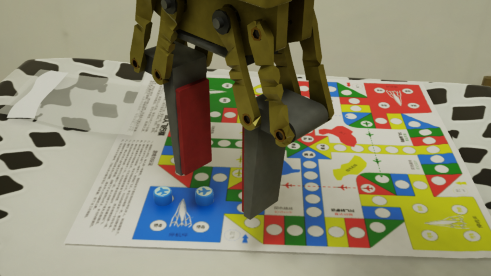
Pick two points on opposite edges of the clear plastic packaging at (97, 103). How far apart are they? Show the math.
True size ≈ 8.8 cm
Opposite edges: (43, 99), (142, 107)
Apparent size = √((142 - 43)² + (107 - 99)²) = 99 px
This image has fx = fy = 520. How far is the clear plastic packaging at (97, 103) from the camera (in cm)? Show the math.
Depth = focal length × true size / apparent size = 520 × 8.8 / 99 = 46.2 cm
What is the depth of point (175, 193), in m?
0.356
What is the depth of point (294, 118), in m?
0.227
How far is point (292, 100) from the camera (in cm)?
24.1
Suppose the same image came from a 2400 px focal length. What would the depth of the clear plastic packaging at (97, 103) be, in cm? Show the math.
Depth = focal length × true size / apparent size = 2400 × 8.8 / 99 = 213.3 cm
